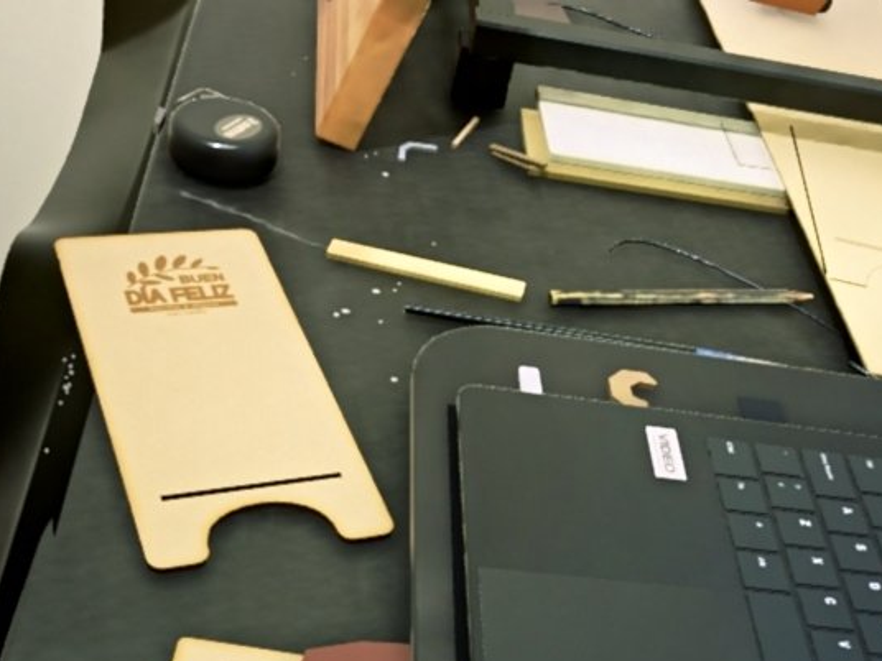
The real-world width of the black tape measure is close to 0.051 meters.
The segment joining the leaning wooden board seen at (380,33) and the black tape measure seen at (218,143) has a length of 0.093 meters.
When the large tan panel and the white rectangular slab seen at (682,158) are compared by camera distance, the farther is the white rectangular slab.
